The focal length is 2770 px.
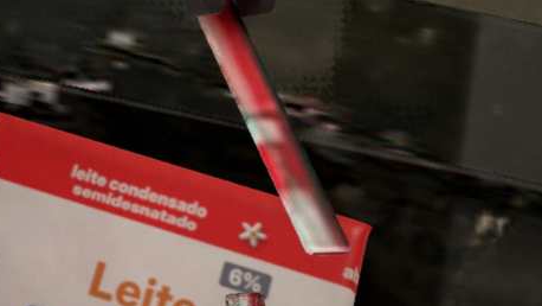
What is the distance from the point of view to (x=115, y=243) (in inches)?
26.24

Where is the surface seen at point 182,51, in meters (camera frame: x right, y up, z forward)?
(-0.023, 0.026, 0.715)

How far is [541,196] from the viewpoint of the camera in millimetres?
702

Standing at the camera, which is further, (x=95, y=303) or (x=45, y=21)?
(x=45, y=21)

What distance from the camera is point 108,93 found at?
2.305ft

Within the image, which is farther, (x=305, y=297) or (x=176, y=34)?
(x=176, y=34)

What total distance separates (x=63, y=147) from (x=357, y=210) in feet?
0.25

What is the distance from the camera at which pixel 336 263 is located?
0.67m

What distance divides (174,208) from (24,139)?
42mm

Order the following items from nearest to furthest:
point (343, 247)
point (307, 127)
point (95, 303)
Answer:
1. point (343, 247)
2. point (95, 303)
3. point (307, 127)

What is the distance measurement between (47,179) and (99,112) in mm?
36

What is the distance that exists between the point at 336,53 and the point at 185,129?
0.152 feet

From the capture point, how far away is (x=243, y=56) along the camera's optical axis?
0.54m

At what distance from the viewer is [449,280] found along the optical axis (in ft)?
2.26

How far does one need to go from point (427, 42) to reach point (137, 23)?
0.251ft

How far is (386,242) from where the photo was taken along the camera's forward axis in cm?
69.5

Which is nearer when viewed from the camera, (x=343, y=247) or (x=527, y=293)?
(x=343, y=247)

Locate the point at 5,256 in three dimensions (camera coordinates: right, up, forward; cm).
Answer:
(-6.4, -2.5, 66.1)

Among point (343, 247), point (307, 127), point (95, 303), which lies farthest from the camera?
point (307, 127)

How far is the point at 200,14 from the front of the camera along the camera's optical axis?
53.6 cm

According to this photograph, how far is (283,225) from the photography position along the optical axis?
67.5 cm

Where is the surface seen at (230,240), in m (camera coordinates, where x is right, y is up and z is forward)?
(-0.010, -0.021, 0.671)

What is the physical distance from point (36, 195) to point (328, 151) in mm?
78
